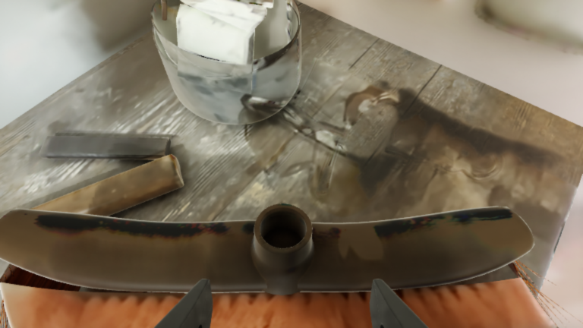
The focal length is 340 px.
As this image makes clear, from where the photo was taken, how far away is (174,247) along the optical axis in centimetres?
21.3

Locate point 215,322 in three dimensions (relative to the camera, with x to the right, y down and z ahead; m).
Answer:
(-0.047, 0.099, 0.213)

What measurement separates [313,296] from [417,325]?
12.5 cm

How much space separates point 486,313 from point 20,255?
0.286 metres

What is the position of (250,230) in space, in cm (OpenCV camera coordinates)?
(-2.6, 4.3, 22.1)

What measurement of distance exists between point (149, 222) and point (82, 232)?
3.9 centimetres

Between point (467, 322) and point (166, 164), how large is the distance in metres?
0.283

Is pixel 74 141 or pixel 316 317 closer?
pixel 316 317

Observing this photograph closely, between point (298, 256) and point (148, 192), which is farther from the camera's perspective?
point (148, 192)

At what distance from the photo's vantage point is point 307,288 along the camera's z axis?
20.0cm

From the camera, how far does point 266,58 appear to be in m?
0.324

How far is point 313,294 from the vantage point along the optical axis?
20.9 cm

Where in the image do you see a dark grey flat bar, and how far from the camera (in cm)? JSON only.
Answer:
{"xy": [102, 151], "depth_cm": 36.6}

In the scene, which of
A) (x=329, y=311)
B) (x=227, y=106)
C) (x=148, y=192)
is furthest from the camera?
(x=227, y=106)

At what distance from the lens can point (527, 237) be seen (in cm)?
21.0

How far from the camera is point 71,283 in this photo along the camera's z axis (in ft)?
0.649

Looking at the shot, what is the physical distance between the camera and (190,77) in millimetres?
322

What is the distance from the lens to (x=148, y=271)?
202mm
